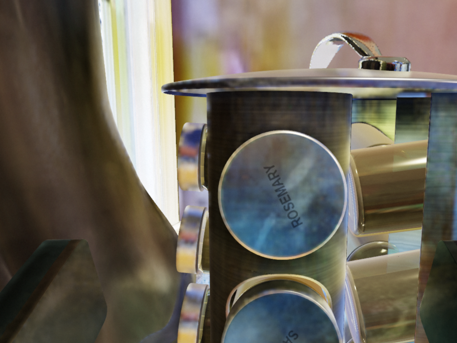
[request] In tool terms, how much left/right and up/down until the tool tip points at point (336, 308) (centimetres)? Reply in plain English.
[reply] To face point (336, 308) head-on, the hand should translate 3.1 cm right and 8.7 cm down.
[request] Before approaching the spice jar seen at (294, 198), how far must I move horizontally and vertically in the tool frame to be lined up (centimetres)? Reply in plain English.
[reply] In the gripper's own frame, pointing the fingers straight at the spice jar seen at (294, 198) calls for a shift of 1.0 cm right and 1.7 cm down.
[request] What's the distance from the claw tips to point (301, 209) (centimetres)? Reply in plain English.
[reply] Point (301, 209) is located 4.9 cm from the end effector's fingertips.
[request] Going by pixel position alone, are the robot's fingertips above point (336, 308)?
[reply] Yes.
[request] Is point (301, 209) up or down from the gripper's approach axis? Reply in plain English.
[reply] To aim directly at point (301, 209), the end effector must shift, in its own frame, down.
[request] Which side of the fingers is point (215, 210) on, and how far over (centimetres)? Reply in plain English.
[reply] The lateral move that lines the hand up with point (215, 210) is 2.4 cm left.
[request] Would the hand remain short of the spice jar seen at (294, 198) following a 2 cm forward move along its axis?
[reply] yes
